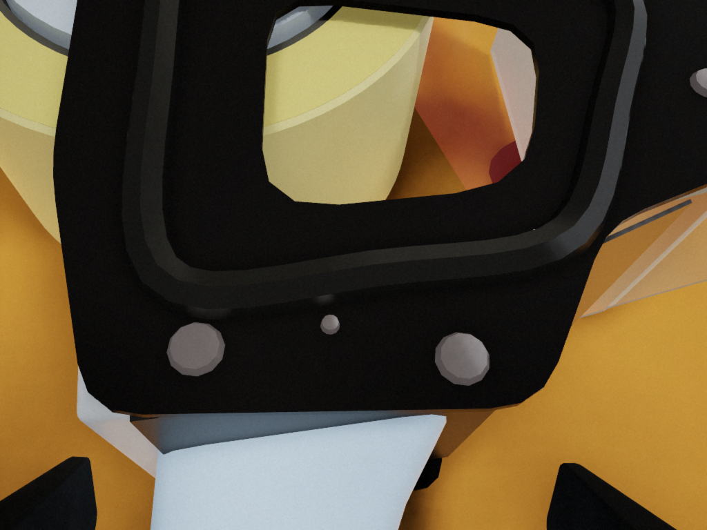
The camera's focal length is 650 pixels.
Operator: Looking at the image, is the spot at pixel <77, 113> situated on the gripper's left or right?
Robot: Left.
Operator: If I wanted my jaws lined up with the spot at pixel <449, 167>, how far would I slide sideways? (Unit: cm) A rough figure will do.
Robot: Approximately 3 cm to the right.
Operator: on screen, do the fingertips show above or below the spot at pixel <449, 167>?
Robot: The fingertips appear below the spot at pixel <449, 167> in the image.
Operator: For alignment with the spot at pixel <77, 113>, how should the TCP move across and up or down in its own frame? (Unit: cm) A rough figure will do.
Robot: The gripper should go 4 cm to the left and 6 cm up.
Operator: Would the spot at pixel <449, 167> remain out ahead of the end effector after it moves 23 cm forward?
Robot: no
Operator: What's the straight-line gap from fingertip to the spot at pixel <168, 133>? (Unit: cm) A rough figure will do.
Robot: The gap is 6 cm.
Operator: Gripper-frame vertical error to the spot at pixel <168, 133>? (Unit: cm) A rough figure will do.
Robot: Move 6 cm up.
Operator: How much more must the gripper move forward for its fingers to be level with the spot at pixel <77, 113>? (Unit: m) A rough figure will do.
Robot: I'd say 0.02 m.
